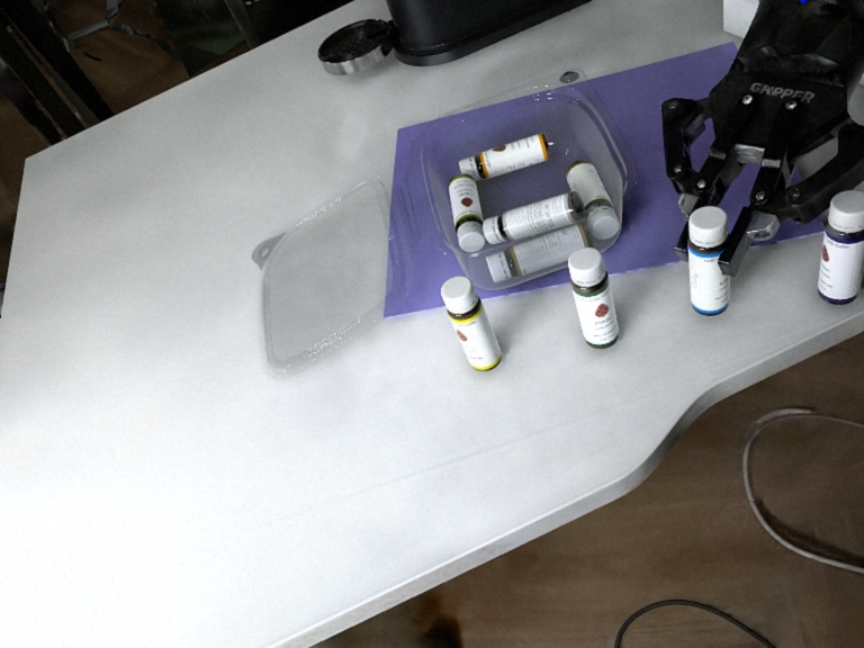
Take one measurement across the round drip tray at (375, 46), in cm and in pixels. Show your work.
True span: about 9.5 cm
Edges: (320, 62), (398, 29)
Span in the image = sqrt((398 - 320)^2 + (62 - 29)^2) = 85 px
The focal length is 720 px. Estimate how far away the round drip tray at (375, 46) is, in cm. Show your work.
Distance from the camera = focal length * true span / span in the image = 720 * 9.5 / 85 = 80.5 cm
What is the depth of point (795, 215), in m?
0.43
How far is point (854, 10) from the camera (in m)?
0.42
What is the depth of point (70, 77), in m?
1.57
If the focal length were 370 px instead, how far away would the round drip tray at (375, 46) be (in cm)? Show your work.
Distance from the camera = focal length * true span / span in the image = 370 * 9.5 / 85 = 41.4 cm
